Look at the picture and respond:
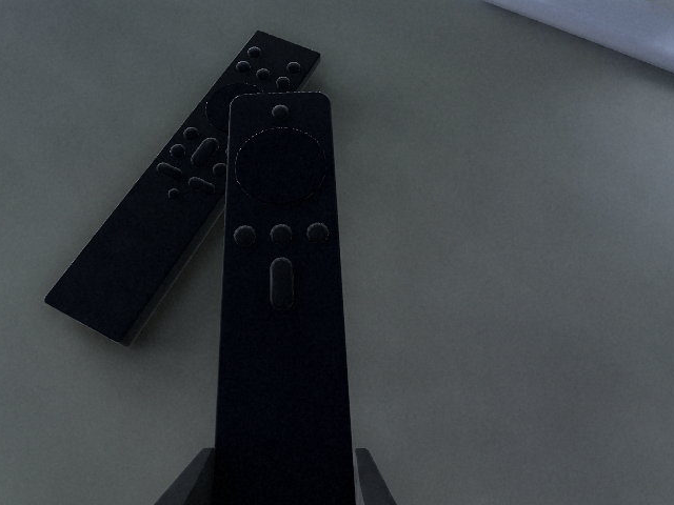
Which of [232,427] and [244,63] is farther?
[244,63]

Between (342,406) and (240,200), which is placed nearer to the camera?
(342,406)

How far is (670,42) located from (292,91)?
0.674 feet

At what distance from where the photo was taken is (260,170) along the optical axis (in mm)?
162

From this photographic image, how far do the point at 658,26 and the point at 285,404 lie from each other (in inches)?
11.30

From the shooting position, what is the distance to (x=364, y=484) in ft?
0.356

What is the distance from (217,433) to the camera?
12.9 centimetres

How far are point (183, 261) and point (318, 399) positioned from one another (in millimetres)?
100

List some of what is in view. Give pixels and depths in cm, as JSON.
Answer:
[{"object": "black remote control", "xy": [278, 447], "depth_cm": 12.8}]

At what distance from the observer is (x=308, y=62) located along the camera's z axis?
0.807ft

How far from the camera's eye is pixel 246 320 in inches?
5.58

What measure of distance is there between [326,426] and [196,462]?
34mm

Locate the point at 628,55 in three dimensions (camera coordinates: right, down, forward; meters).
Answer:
(0.162, -0.110, 0.274)

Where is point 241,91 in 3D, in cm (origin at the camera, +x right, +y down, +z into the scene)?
(-4.7, -7.9, 23.6)

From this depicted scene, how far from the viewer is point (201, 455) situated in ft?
0.396

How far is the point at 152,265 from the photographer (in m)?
0.197

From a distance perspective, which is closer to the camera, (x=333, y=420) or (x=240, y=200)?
(x=333, y=420)

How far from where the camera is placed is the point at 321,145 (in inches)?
6.59
